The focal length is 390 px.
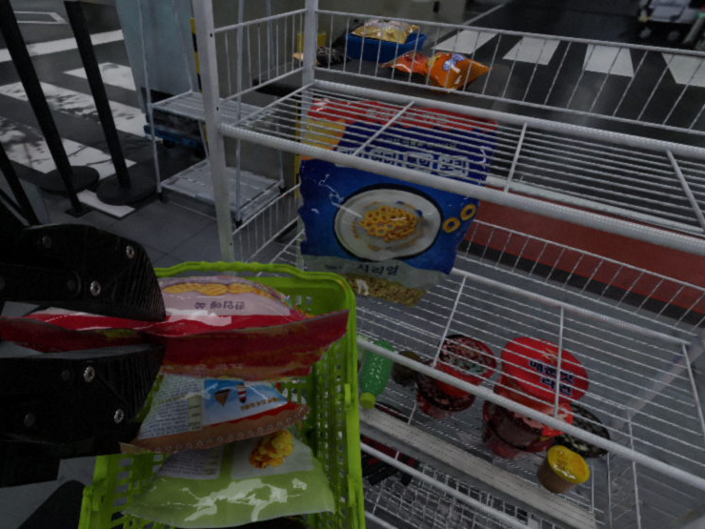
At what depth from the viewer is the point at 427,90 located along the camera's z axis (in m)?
1.361

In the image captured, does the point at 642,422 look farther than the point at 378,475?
Yes

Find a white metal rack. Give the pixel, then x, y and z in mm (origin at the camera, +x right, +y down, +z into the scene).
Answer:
(190, 109), at (-778, -725, 1824)

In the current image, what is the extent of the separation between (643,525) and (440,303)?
862 millimetres

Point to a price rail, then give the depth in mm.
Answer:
(537,496), 702 mm

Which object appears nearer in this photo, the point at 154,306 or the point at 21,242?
the point at 21,242

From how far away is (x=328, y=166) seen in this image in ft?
1.951

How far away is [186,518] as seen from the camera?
304 mm

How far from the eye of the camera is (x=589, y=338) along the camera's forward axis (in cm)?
159.1

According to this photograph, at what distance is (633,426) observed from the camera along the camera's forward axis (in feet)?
4.273

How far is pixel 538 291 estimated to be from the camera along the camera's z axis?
5.862ft

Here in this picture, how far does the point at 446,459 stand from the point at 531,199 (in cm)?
53.2

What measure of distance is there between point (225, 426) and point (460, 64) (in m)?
1.309

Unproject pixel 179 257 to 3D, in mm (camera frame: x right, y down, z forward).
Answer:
(-783, -26, 1682)

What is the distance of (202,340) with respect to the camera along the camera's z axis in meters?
0.183

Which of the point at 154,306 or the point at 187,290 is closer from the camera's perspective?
the point at 154,306

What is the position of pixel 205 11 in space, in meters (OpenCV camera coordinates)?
(-0.155, -0.258, 0.408)

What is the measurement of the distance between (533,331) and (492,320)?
151 millimetres

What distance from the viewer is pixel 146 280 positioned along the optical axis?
5.95 inches
